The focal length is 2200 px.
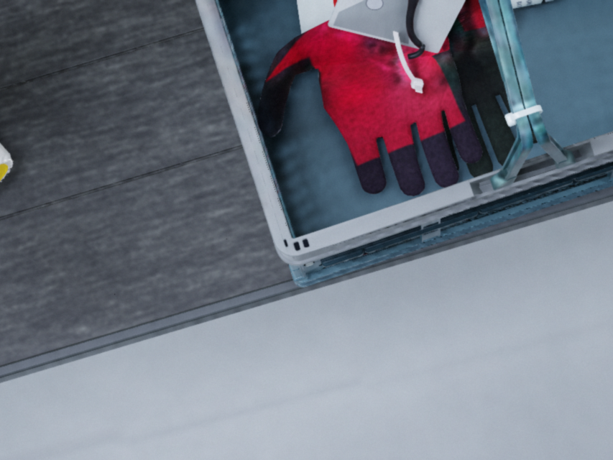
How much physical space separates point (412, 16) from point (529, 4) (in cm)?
8.0

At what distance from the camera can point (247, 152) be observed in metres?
1.24

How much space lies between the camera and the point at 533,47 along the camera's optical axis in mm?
1379

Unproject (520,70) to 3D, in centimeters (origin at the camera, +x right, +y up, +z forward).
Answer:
(10.9, 8.1, 112.4)

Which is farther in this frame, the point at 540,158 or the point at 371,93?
the point at 371,93

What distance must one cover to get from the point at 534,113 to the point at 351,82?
269 millimetres

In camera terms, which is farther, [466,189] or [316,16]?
[316,16]

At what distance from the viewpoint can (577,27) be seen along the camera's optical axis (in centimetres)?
137.9

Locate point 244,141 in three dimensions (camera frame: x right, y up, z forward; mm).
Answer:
(-35, 50, 1240)

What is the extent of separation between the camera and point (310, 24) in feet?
4.54

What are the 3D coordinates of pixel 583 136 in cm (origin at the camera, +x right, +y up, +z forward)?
(17.2, 5.8, 136.8)

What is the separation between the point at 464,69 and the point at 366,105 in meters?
0.07

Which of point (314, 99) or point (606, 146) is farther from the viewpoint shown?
point (314, 99)

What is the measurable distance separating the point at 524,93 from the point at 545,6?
0.27 metres

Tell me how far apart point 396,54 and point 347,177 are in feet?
0.27

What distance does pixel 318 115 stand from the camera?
1.38 metres

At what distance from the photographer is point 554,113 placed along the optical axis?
1371mm

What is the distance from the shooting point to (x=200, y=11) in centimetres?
125.0

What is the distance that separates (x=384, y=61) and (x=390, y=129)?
0.144 ft

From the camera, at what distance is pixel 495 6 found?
1.13m

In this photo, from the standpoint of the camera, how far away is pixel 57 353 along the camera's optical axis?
1374 millimetres
